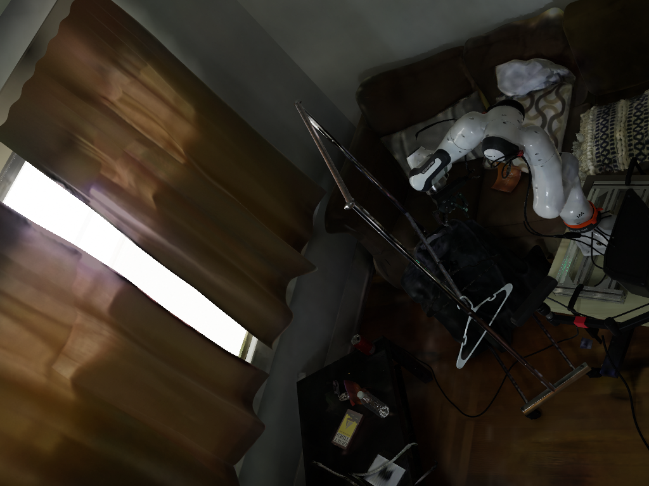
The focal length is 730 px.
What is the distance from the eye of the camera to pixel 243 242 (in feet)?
11.978

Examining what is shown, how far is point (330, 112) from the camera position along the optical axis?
460.9cm

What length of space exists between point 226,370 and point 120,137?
1.174 metres

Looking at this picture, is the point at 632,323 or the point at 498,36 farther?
the point at 498,36

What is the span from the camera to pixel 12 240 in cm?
270.9

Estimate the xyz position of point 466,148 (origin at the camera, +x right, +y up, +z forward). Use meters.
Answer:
(0.485, 0.323, 2.489)

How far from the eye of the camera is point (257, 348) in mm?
3744

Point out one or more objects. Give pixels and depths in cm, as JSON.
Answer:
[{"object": "white paper card", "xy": [390, 474], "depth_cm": 314.8}, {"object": "white cloth", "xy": [518, 81], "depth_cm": 356.2}, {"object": "metal clothes rack", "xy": [529, 410], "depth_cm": 329.2}, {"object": "clear water bottle", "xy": [381, 408], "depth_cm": 330.0}, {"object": "curtain", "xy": [192, 212], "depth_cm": 342.7}]

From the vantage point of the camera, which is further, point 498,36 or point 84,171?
point 498,36

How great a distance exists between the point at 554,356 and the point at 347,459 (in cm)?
109.9

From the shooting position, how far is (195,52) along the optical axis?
3797 millimetres

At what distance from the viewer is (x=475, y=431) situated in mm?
3529

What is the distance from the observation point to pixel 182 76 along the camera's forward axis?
348.2 cm

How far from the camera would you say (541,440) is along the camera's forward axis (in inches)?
129.28

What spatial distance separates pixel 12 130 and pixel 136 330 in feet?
3.081

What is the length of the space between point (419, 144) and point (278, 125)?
82.5cm

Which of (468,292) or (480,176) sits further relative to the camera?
(480,176)

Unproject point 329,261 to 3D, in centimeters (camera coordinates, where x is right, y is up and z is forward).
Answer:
(3.2, -10.8, 436.7)
